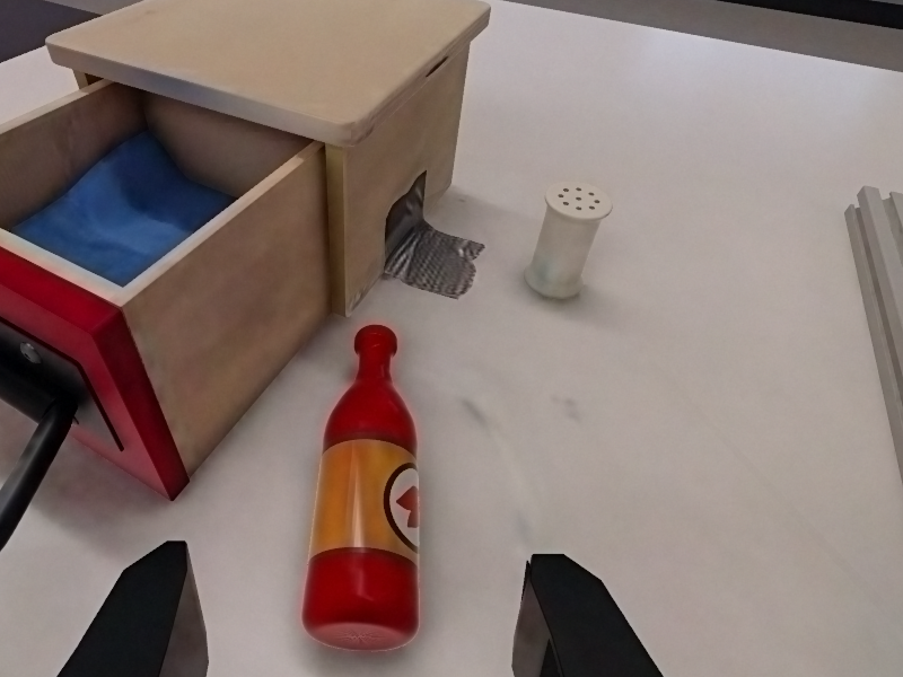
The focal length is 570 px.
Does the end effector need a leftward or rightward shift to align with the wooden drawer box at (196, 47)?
Left.
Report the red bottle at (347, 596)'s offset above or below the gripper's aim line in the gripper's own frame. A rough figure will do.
2 inches down.
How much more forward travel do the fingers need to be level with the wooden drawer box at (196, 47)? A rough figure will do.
About 8 inches.
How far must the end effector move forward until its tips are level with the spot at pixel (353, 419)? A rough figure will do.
About 3 inches.
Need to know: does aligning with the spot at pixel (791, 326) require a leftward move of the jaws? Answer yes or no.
No.
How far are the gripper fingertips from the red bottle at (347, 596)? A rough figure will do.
About 2 inches.
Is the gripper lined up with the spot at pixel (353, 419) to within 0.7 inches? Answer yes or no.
No.
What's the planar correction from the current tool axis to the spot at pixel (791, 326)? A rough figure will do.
8 inches right; 2 inches down.
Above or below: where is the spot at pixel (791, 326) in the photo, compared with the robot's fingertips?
Above.
